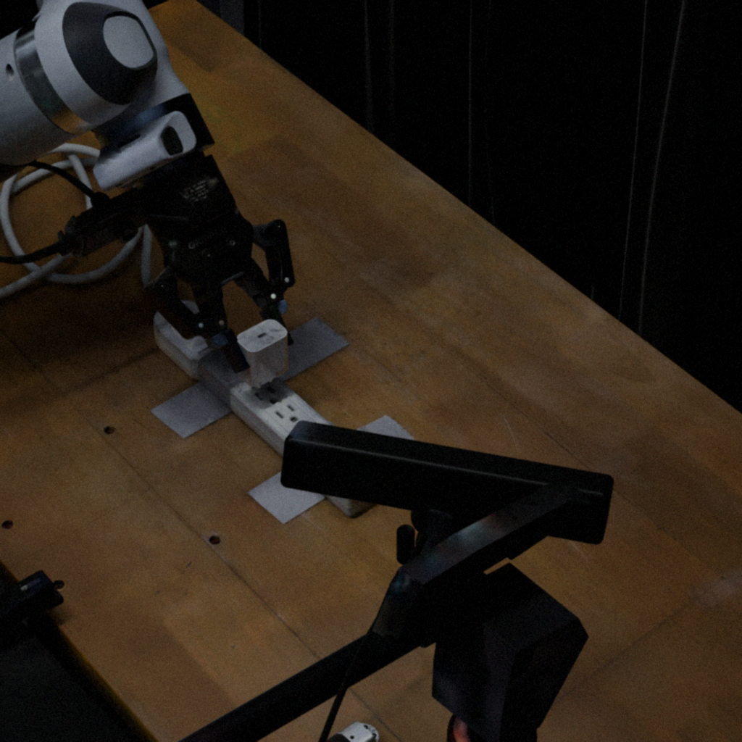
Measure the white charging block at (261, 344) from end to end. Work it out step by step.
True size ≈ 5.3 cm
Edge pixels: (261, 321), (263, 383)
Size in pixels = √((263 − 261)² + (383 − 321)²) = 62 px
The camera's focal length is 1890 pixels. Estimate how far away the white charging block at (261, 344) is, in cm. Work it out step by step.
Distance from the camera = focal length × true size / size in pixels = 1890 × 5.3 / 62 = 161.6 cm
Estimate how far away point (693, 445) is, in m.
1.642
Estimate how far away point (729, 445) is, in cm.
164.2
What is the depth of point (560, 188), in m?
1.835
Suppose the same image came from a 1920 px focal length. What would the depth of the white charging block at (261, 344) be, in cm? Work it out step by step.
Distance from the camera = focal length × true size / size in pixels = 1920 × 5.3 / 62 = 164.1 cm
